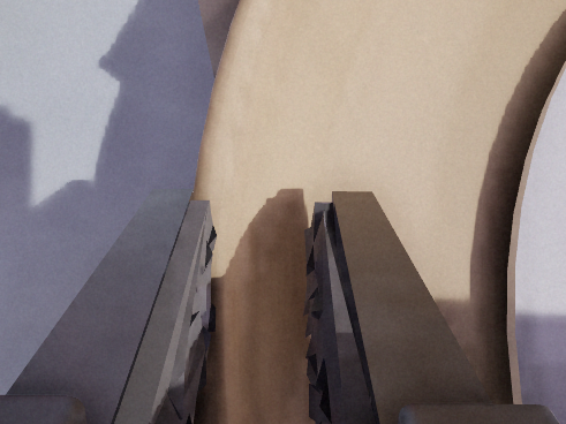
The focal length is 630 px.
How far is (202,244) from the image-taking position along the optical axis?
60 millimetres

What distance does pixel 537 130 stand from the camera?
8.9 cm

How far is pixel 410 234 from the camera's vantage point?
9.1cm

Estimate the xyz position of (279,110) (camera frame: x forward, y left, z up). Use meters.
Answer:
(0.083, 0.000, 0.013)

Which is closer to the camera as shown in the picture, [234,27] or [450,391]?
[450,391]

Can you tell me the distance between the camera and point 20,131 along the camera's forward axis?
0.516ft

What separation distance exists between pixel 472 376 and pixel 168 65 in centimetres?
13.9

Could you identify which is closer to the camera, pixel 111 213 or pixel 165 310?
pixel 165 310

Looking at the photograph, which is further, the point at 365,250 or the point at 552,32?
the point at 552,32

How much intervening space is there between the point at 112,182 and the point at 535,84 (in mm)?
99

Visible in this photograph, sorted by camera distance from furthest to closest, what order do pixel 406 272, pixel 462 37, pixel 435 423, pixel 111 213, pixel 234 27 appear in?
pixel 111 213 > pixel 462 37 > pixel 234 27 > pixel 406 272 > pixel 435 423

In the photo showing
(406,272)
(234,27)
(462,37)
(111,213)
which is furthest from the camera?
(111,213)

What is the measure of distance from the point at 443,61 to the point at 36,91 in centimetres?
10.9

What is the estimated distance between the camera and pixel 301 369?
0.079 m

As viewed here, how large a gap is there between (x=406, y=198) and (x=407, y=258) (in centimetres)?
3.9

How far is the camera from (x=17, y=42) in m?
0.164

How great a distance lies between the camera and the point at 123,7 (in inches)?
6.60

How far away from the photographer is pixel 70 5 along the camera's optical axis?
0.168m

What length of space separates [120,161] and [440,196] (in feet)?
0.295

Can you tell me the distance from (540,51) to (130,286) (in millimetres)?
79

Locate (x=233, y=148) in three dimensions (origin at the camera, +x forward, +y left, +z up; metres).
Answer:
(0.072, 0.006, 0.007)

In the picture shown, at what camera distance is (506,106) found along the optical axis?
3.81 inches

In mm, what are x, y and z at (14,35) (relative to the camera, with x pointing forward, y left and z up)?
(165, 71, 47)
